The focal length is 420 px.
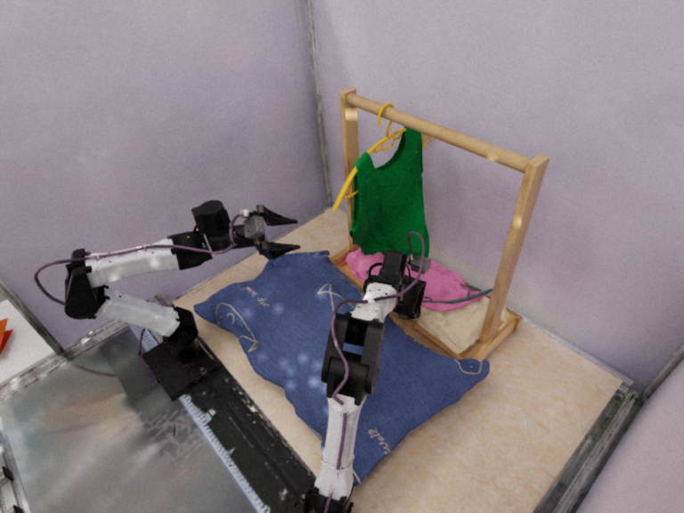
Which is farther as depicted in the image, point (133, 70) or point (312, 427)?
point (133, 70)

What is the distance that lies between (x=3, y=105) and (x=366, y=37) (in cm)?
89.7

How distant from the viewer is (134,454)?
3.312 feet

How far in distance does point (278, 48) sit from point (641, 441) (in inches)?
52.02

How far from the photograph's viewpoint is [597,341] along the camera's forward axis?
1.12 meters

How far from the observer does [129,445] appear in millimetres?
1027

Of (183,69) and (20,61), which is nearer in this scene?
(20,61)

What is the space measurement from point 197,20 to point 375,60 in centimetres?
48.8

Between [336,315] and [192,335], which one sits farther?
[192,335]

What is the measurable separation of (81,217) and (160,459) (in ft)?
2.15

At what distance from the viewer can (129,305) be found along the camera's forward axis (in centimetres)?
98.5

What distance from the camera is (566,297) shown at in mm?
1119

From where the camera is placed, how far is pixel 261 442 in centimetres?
100.9

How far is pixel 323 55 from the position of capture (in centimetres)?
135.9

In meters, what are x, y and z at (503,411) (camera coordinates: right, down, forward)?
(0.394, 0.376, 1.024)

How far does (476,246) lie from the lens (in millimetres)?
1274

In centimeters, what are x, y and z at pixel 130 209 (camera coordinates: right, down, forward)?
(-60.7, -13.4, 120.5)

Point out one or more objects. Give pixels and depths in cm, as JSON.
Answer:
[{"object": "wooden clothes rack", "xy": [533, 182], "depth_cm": 77.6}]
